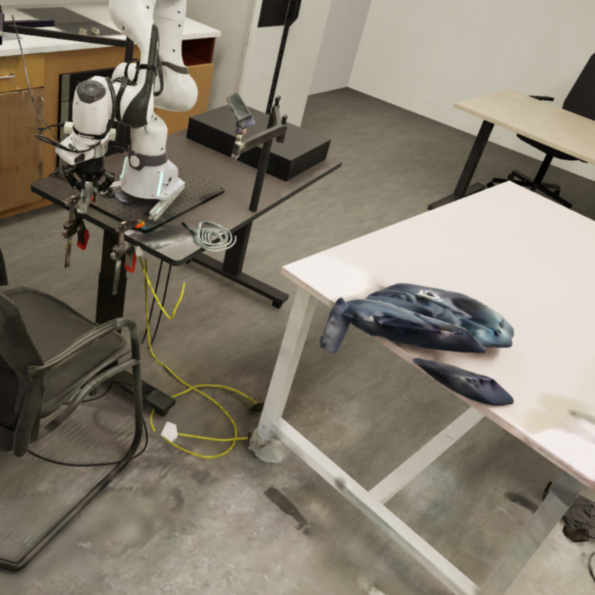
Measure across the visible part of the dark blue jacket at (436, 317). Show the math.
Physical size ≈ 46.6 cm
Edge pixels: (328, 317), (504, 318)
Size in pixels = √((504 − 328)² + (318 − 317)²) = 176 px
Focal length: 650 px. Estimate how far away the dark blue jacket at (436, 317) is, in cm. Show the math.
Depth = focal length × physical size ÷ size in pixels = 650 × 46.6 ÷ 176 = 172.1 cm
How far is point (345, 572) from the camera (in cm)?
202.3
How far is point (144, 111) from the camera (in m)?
1.634
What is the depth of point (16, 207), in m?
3.351
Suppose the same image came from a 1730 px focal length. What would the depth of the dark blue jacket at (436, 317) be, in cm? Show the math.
Depth = focal length × physical size ÷ size in pixels = 1730 × 46.6 ÷ 176 = 458.1 cm
